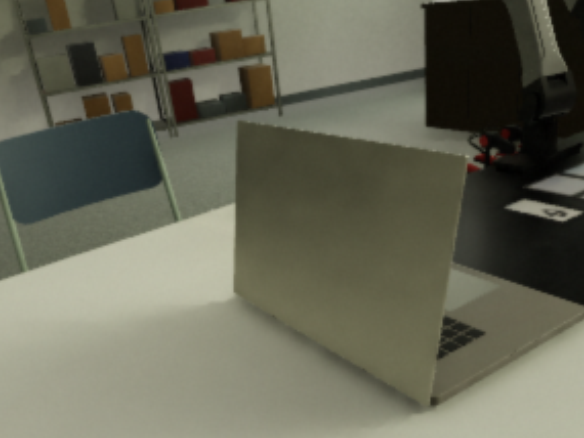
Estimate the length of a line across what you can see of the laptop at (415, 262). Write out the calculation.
Real span ≈ 41.8 cm
Edge pixels: (236, 157), (547, 340)
Span in pixels = sqrt((547 - 236)^2 + (340 - 157)^2) = 361 px
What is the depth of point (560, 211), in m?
0.994
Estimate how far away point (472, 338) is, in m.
0.655
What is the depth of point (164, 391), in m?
0.674
